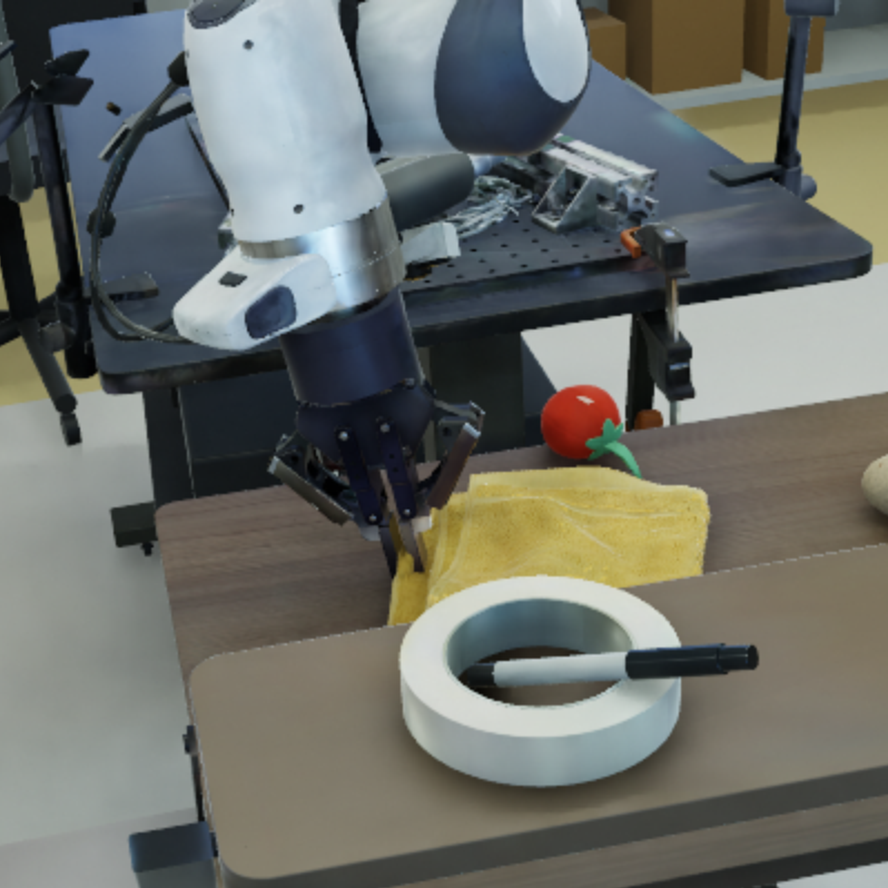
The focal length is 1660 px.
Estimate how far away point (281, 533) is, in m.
1.087
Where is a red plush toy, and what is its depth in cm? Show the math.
Position in the image: (588, 410)
Endpoints: (587, 458), (606, 391)
Size in the image = √((606 - 587)² + (458 - 391)²) = 70 px
Actual size ≈ 4.7 cm
Depth = focal length · actual size / size in the image = 1660 · 4.7 / 70 = 111.5 cm
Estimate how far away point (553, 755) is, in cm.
62.9
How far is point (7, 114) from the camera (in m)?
1.208
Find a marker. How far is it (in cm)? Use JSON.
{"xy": [475, 677], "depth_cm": 68.9}
